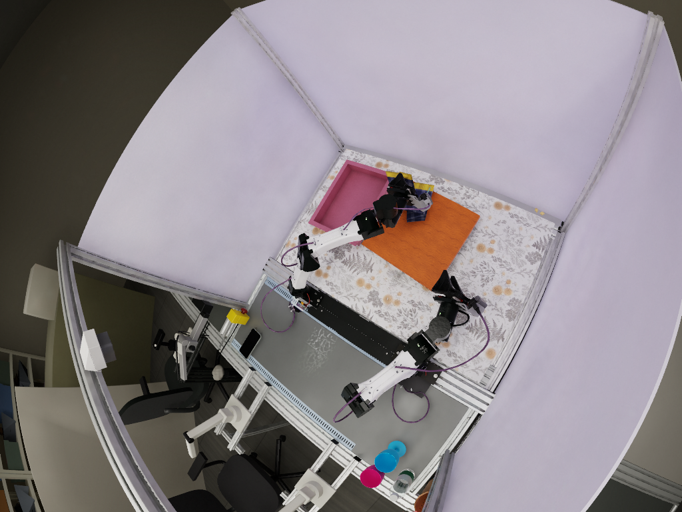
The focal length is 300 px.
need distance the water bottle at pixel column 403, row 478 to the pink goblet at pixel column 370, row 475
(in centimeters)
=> 13 cm
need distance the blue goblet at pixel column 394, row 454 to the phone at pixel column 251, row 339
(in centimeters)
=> 89 cm
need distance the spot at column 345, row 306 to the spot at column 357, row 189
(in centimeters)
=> 57 cm
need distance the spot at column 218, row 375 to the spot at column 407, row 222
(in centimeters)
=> 130 cm
